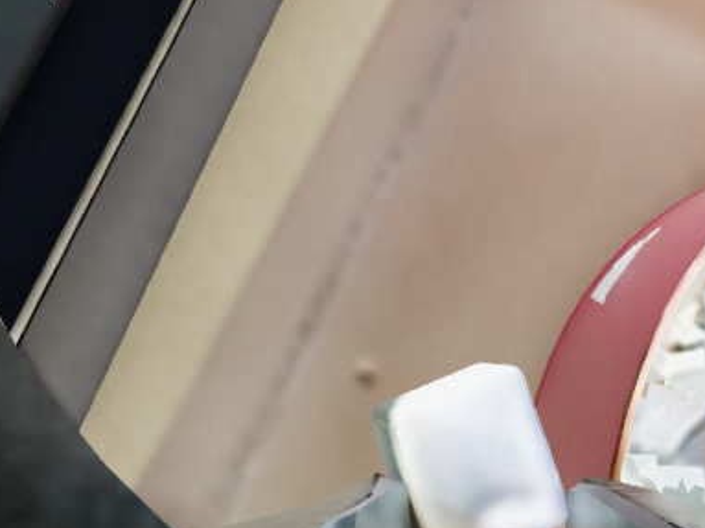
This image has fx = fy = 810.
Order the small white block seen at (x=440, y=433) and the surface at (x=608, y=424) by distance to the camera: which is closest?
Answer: small white block seen at (x=440, y=433)
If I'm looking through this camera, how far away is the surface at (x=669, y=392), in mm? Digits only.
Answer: 278
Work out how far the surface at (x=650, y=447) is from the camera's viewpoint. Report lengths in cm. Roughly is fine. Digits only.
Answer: 27
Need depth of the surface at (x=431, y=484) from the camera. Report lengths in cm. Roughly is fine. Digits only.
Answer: 10
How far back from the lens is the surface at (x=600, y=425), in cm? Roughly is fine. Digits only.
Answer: 23
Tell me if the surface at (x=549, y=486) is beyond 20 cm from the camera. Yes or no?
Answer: No.
